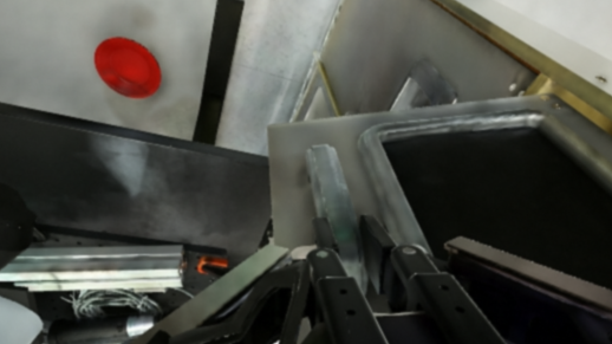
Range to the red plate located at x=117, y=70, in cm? The depth is 97.2cm.
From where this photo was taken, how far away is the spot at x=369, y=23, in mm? I'd say 720mm.
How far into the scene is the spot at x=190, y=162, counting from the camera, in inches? Close to 14.6in.
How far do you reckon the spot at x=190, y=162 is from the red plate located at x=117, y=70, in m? Around 0.781m, point to point.
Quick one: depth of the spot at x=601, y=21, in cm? About 109.3cm from the camera.
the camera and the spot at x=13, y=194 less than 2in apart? no
